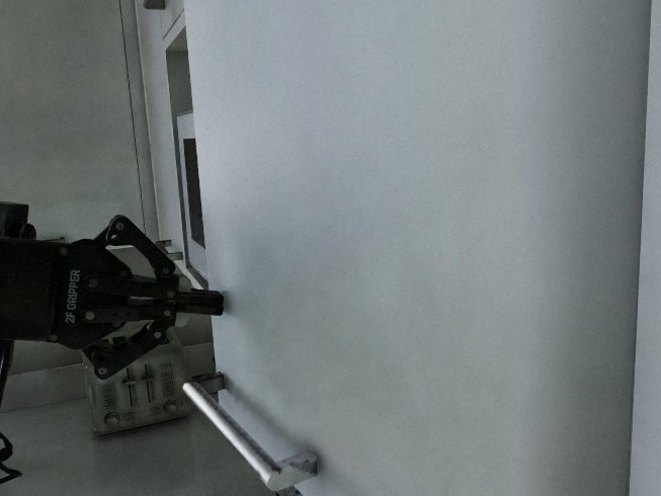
> Camera-to-point at (61, 271) range (m)? Format: JSON
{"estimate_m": 0.426}
> Check if the point at (336, 214) is closer to camera than the point at (165, 65). Format: JSON
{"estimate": true}
> Please estimate how far the point at (153, 419) lies from the point at (155, 20). Measure in m. Format: JSON
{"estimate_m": 1.016}
